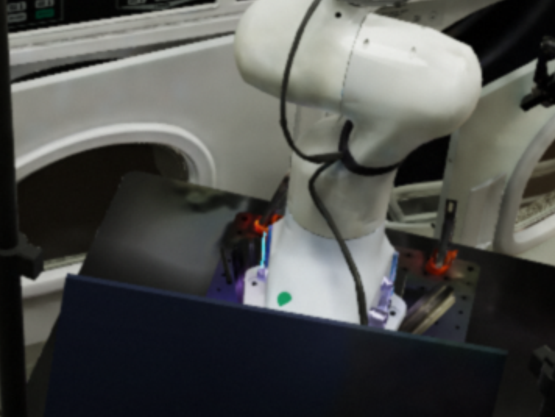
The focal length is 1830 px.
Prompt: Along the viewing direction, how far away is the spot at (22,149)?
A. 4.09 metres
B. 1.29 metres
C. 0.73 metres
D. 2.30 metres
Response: D

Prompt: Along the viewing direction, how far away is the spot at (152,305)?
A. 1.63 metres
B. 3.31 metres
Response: A

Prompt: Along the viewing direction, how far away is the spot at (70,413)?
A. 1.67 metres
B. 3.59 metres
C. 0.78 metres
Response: A

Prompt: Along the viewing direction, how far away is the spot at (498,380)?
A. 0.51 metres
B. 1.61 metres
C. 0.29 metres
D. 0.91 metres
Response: B

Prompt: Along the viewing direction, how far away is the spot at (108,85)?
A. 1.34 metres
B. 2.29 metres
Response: B

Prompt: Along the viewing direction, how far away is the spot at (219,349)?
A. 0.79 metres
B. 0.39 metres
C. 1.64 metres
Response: C

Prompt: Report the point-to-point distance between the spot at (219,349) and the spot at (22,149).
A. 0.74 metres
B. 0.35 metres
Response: A

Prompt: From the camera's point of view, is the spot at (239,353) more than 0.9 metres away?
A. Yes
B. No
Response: A

